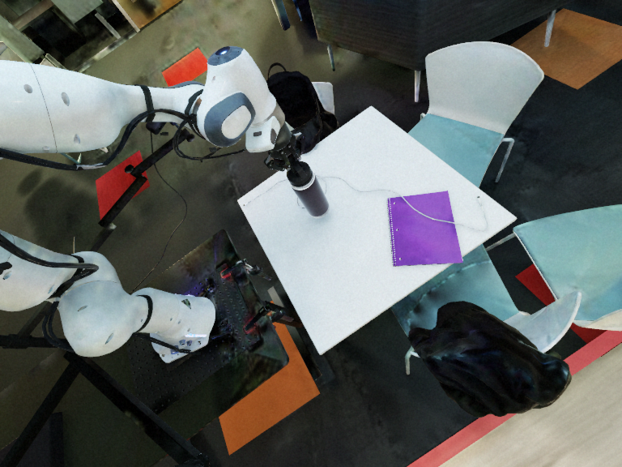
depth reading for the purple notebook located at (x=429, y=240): 0.86 metres
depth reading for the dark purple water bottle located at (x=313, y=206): 0.90 metres
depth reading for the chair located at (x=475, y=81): 1.18 metres
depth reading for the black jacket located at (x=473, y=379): 0.56 metres
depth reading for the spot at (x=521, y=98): 1.07 metres
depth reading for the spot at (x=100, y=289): 0.53 metres
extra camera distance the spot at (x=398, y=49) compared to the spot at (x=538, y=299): 0.49 metres
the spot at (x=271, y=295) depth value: 1.68 metres
